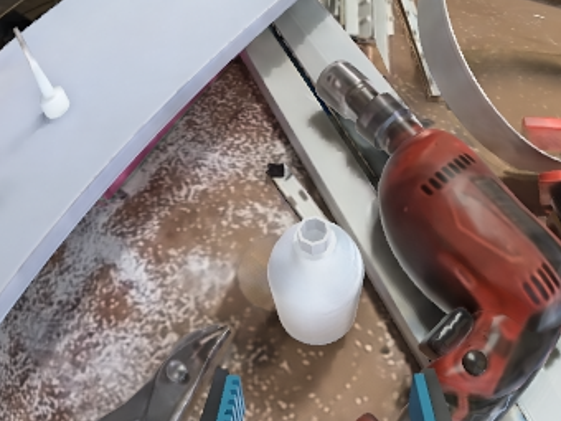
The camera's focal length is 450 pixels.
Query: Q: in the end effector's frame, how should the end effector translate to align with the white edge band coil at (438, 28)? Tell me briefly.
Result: Roughly 3.3 inches right and 4.1 inches up.
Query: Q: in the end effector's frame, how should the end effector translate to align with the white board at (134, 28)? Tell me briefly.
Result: Roughly 5.8 inches left and 4.2 inches up.
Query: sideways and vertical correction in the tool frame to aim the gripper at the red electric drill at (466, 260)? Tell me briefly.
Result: The gripper should go 3.0 inches right and 0.6 inches down.
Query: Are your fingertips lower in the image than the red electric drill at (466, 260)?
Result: Yes.
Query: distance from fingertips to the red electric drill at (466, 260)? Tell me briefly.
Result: 5.2 inches from the fingertips.
